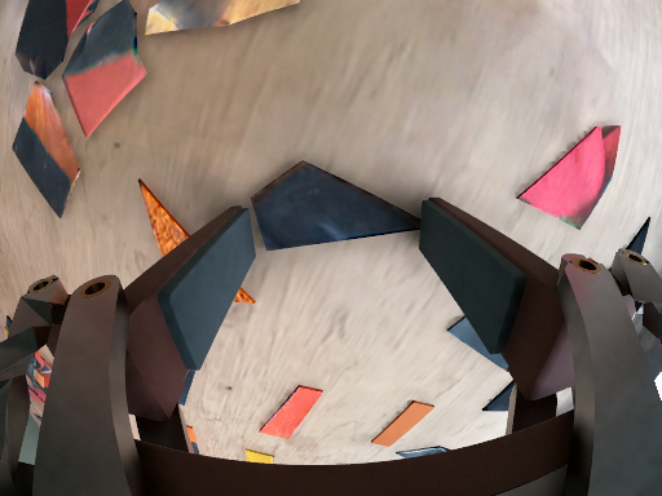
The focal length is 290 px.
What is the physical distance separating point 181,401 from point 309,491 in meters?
0.18

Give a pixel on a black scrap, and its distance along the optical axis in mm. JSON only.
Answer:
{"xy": [639, 239], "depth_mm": 105}

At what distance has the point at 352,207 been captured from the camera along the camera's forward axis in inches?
3.91

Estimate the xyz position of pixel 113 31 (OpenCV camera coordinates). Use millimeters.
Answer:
(-88, -87, 68)

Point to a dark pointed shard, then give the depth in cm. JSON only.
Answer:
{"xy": [278, 208], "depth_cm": 9.9}

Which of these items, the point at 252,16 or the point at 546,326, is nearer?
the point at 546,326

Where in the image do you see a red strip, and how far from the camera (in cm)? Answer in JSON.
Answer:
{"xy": [295, 403], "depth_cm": 14.2}

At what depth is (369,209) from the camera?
100mm

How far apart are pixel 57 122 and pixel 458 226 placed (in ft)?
0.55

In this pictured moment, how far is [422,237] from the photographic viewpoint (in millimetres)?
101

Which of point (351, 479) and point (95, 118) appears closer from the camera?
point (351, 479)

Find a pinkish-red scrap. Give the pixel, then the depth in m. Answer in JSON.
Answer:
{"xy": [574, 187], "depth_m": 0.095}

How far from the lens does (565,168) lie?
9.2 cm

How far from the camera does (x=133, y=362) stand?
35 millimetres

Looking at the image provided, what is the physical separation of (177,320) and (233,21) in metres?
0.10

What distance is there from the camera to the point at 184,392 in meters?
0.14

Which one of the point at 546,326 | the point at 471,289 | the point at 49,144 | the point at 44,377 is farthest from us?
the point at 44,377

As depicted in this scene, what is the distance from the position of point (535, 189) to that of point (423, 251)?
58mm

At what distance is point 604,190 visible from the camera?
0.10 meters

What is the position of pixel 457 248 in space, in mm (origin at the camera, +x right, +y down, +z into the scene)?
(33, 0, 71)

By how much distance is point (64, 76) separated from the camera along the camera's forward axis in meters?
0.07
